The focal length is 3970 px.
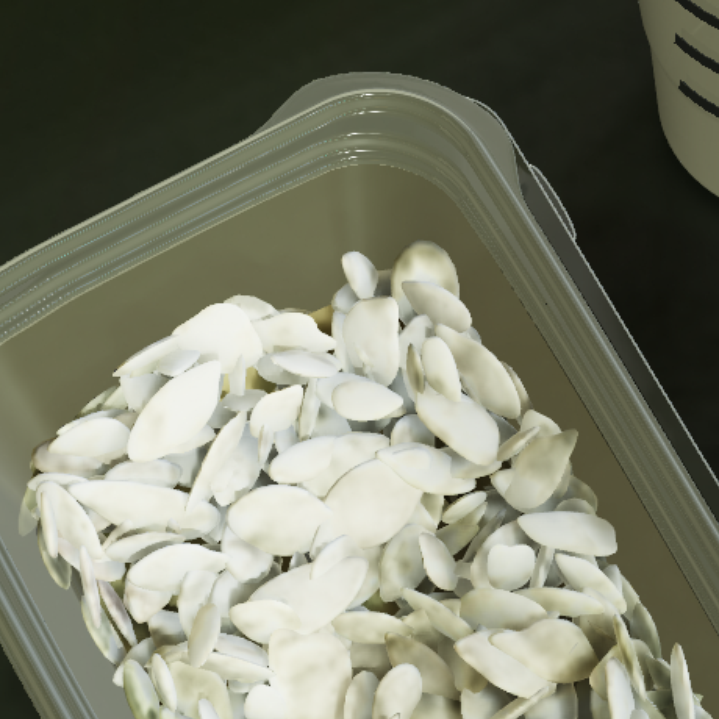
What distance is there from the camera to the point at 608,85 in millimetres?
898

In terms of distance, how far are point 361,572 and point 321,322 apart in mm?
62

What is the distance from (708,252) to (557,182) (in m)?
0.038

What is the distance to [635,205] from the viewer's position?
2.913 feet

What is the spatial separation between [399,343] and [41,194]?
0.101 m

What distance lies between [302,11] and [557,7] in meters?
0.058

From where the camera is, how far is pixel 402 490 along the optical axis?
83.2 cm

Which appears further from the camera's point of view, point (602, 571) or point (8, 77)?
point (8, 77)

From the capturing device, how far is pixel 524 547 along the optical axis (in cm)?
81.8

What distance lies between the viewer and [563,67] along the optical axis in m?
0.900

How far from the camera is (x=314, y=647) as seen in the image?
825mm

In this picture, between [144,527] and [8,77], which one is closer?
[144,527]

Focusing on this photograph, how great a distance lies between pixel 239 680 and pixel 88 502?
0.166 ft

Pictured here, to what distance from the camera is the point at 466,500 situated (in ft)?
2.731

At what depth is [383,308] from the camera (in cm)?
83.6

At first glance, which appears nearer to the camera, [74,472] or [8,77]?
[74,472]

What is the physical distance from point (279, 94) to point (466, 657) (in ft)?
0.515

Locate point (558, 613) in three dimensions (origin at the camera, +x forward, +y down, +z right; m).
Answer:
(0.822, 0.053, 0.041)

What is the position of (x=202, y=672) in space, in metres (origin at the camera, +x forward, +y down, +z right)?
(0.827, 0.065, -0.033)

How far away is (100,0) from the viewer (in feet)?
2.986

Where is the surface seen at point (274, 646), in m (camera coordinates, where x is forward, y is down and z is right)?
(0.823, 0.060, -0.018)
